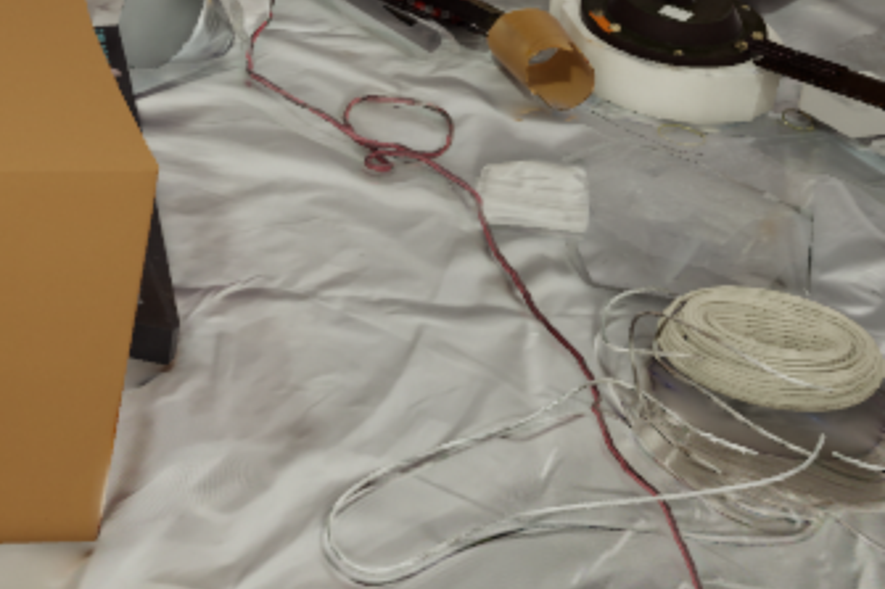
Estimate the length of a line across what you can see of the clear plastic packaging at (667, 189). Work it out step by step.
Actual span ~ 22.0 cm
Edges: (586, 163), (800, 232)
Span in pixels = sqrt((800 - 586)**2 + (232 - 163)**2) = 225 px
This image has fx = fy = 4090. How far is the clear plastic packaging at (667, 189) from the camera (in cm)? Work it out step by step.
Depth = focal length * actual span / span in pixels = 4090 * 22.0 / 225 = 399.9 cm
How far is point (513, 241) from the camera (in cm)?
379.3
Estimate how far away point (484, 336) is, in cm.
363.5
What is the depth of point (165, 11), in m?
4.07
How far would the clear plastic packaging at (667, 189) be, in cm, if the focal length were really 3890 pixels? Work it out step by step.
Depth = focal length * actual span / span in pixels = 3890 * 22.0 / 225 = 380.4 cm
